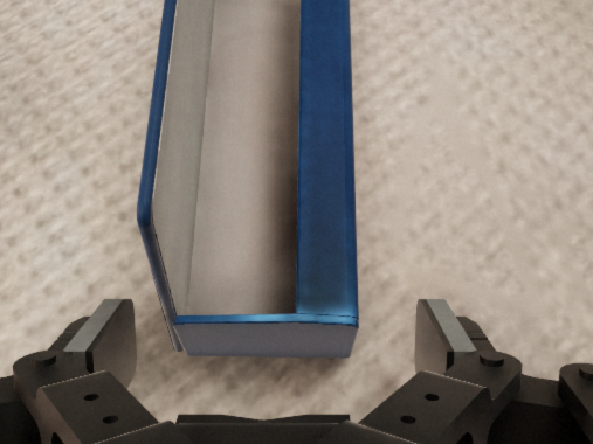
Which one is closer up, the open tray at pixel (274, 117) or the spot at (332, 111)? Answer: the spot at (332, 111)
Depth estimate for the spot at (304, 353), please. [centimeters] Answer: about 20.3 centimeters
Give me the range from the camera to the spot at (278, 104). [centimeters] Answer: about 24.6 centimeters
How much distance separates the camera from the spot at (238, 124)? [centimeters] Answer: about 24.2 centimeters
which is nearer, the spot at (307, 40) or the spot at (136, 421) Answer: the spot at (136, 421)
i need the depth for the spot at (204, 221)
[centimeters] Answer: about 22.5 centimeters
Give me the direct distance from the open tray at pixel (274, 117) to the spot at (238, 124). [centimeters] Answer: about 1.3 centimeters
